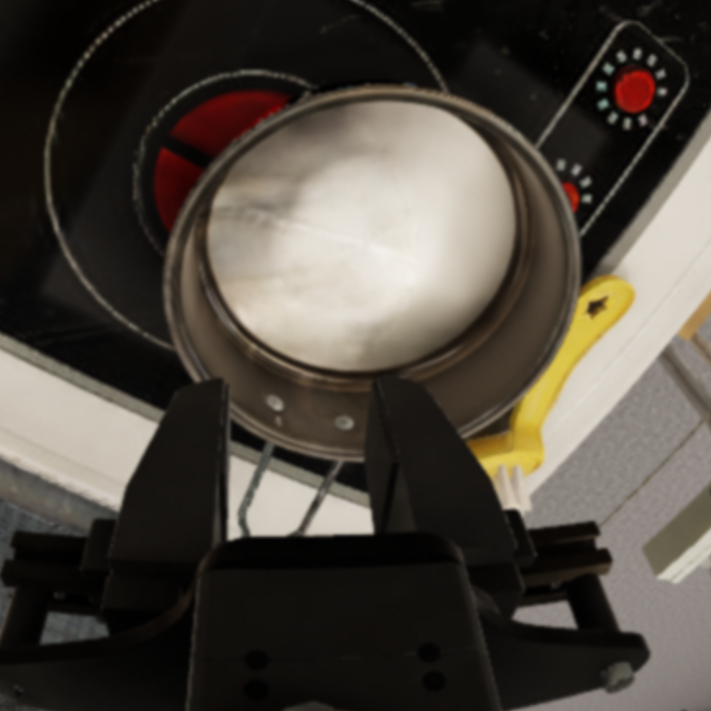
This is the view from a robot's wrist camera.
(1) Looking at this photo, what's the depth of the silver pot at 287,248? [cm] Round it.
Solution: I'd estimate 17 cm.
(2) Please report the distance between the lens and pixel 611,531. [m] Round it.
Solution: Close to 1.35 m.
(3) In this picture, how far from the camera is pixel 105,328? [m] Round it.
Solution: Depth: 0.18 m.
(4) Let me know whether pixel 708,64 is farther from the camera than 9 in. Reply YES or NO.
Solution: NO
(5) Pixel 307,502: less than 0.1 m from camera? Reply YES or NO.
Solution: NO
